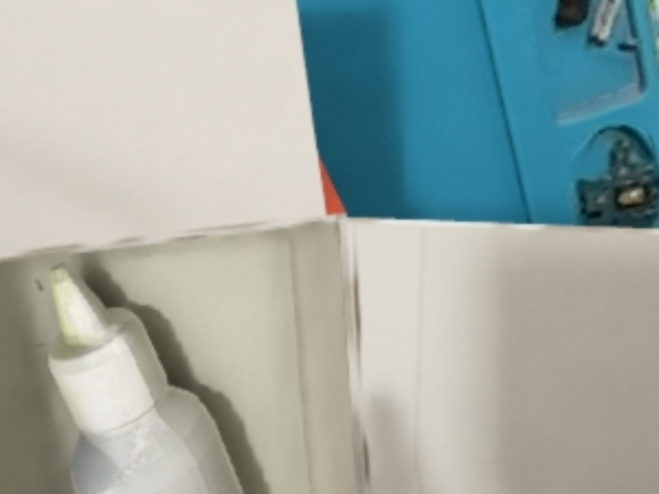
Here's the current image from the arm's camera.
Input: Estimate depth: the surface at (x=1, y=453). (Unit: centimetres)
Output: About 28.1 cm from the camera.
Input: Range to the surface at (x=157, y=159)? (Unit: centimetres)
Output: That's 15.9 cm.
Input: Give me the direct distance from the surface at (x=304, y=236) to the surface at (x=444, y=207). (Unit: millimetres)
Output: I'd say 59 mm.
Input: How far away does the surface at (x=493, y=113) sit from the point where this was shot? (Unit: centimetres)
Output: The depth is 26.9 cm.
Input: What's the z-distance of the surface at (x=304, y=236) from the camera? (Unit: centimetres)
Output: About 22.9 cm.
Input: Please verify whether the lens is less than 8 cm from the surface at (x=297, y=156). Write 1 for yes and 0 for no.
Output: 0
